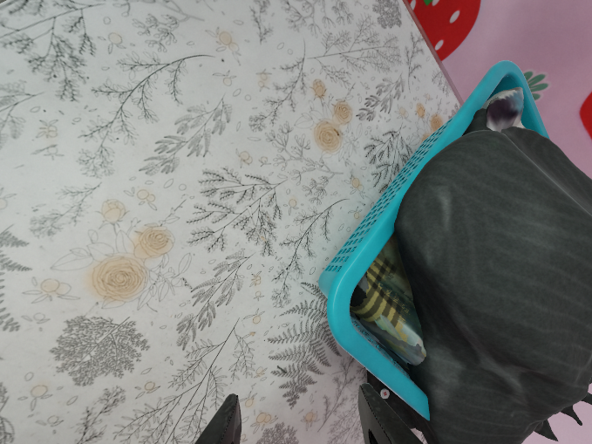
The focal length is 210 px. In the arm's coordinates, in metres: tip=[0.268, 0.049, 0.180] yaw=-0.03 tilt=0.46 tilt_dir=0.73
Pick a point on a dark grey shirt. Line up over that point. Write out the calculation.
Dark grey shirt: pixel (515, 290)
Where the gripper would land: (247, 309)
Error right in the image ≈ 0.132 m
Error up in the image ≈ 0.034 m
Image right, in the arm's axes = (cos(yaw), sin(yaw)) = (cos(-0.03), sin(-0.03)) = (1.000, -0.030)
Image up, in the arm's axes = (-sin(yaw), cos(yaw)) = (0.030, 1.000)
Move = error right * image right + error up * image up = 0.132 * (1.000, -0.030) + 0.034 * (0.030, 1.000) = (0.133, 0.030) m
New position = tip + move = (0.268, 0.049) + (0.133, 0.030) = (0.401, 0.079) m
Distance to move = sqrt(0.133^2 + 0.030^2) = 0.136 m
Already lined up (within 0.02 m)? 0.136 >= 0.02, so no
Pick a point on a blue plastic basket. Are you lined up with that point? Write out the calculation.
Blue plastic basket: pixel (493, 79)
Where the gripper would land: (247, 309)
Error right in the image ≈ 0.236 m
Error up in the image ≈ 0.224 m
Image right, in the arm's axes = (cos(yaw), sin(yaw)) = (cos(-0.03), sin(-0.03)) = (1.000, -0.030)
Image up, in the arm's axes = (-sin(yaw), cos(yaw)) = (0.030, 1.000)
Move = error right * image right + error up * image up = 0.236 * (1.000, -0.030) + 0.224 * (0.030, 1.000) = (0.243, 0.217) m
New position = tip + move = (0.268, 0.049) + (0.243, 0.217) = (0.511, 0.266) m
Distance to move = sqrt(0.243^2 + 0.217^2) = 0.326 m
Lined up (within 0.02 m)? 0.326 >= 0.02, so no
